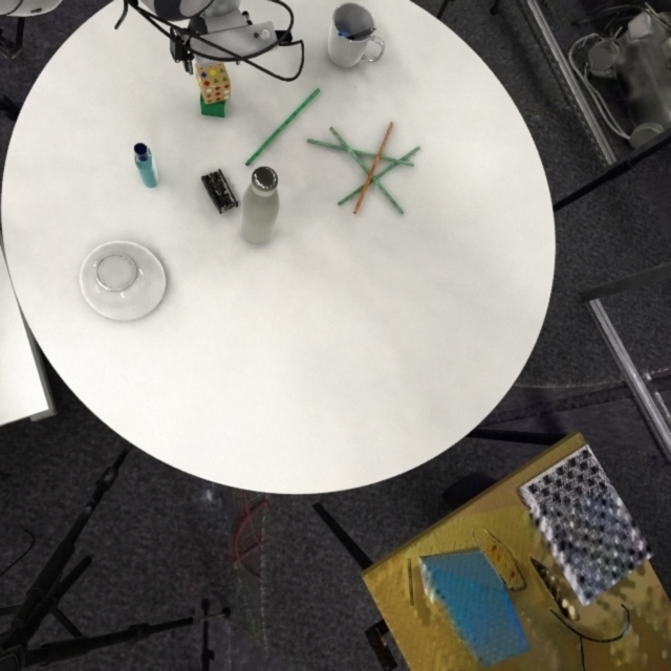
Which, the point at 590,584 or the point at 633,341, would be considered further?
the point at 633,341

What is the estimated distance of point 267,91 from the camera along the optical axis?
1080 millimetres

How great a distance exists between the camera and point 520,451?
1.890 m

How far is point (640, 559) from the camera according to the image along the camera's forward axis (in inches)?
43.99

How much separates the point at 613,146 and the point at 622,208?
288 millimetres

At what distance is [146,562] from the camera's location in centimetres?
156.6

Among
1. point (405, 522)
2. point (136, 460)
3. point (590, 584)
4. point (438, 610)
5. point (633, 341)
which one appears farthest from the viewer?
point (633, 341)

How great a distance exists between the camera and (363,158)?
3.633 feet

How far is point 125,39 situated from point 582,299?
1.842m

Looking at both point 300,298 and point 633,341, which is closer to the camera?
point 300,298

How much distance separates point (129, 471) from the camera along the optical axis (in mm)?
1591

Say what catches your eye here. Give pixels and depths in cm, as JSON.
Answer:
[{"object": "white bowl", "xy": [141, 278], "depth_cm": 90.1}, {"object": "grey bottle", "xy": [255, 234], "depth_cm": 95.5}, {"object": "white cup", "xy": [348, 56], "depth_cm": 107.5}, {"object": "turquoise bottle", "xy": [151, 173], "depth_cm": 94.4}]

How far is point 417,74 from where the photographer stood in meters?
1.167

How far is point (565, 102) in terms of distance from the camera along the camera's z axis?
7.087ft

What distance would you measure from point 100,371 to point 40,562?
966mm

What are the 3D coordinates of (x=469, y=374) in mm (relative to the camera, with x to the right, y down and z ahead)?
(298, 88, 1091)

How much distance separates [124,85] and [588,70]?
2095mm

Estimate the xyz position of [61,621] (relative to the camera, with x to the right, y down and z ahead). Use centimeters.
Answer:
(-46.8, 48.8, 83.6)
